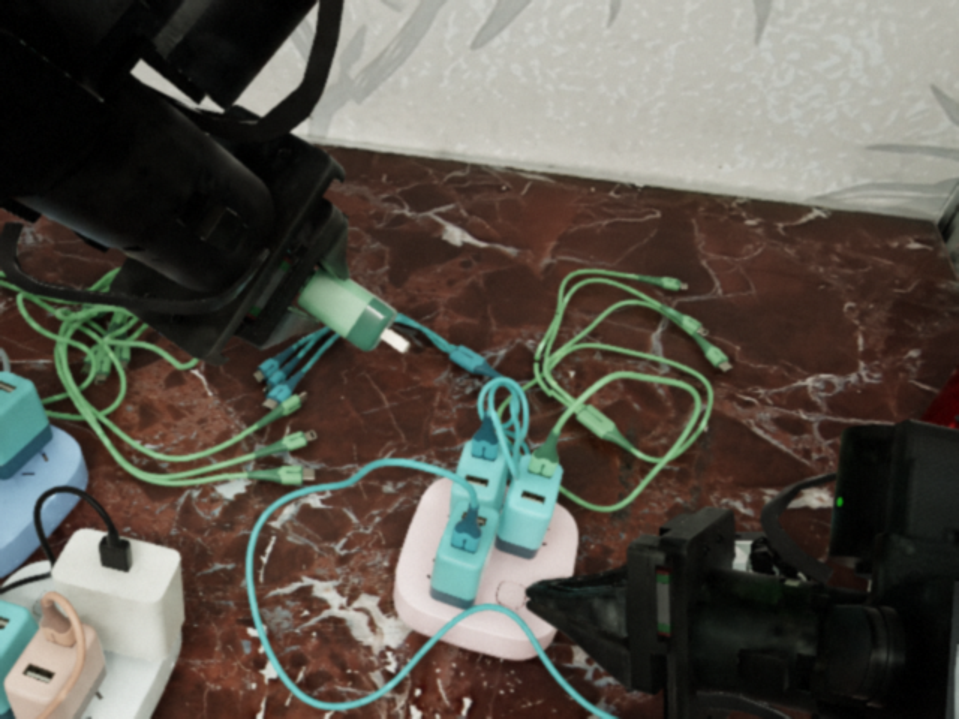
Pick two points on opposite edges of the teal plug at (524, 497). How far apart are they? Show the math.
Actual size ≈ 2.6 cm
Opposite edges: (508, 492), (554, 506)
Size in pixels = √((554 - 508)² + (506 - 492)²) = 48 px
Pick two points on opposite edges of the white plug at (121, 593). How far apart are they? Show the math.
Actual size ≈ 7.2 cm
Opposite edges: (52, 569), (184, 616)
Size in pixels = √((184 - 52)² + (616 - 569)²) = 140 px
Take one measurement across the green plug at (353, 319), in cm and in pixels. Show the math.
Actual size ≈ 2.7 cm
Opposite edges: (342, 336), (371, 293)
Size in pixels = √((371 - 342)² + (336 - 293)²) = 52 px
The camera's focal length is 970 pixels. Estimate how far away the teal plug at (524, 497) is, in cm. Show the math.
Distance from the camera = focal length × actual size / size in pixels = 970 × 2.6 / 48 = 52.5 cm
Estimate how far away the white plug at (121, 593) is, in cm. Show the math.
Distance from the camera = focal length × actual size / size in pixels = 970 × 7.2 / 140 = 49.9 cm
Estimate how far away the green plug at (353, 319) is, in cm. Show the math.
Distance from the camera = focal length × actual size / size in pixels = 970 × 2.7 / 52 = 50.4 cm
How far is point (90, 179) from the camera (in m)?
0.321
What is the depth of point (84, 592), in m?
0.458
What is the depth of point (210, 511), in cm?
59.3
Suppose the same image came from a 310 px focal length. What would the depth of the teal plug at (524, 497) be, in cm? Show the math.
Distance from the camera = focal length × actual size / size in pixels = 310 × 2.6 / 48 = 16.8 cm
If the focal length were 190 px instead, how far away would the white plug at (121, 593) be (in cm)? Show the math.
Distance from the camera = focal length × actual size / size in pixels = 190 × 7.2 / 140 = 9.8 cm
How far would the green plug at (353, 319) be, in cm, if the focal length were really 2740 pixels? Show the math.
Distance from the camera = focal length × actual size / size in pixels = 2740 × 2.7 / 52 = 142.3 cm
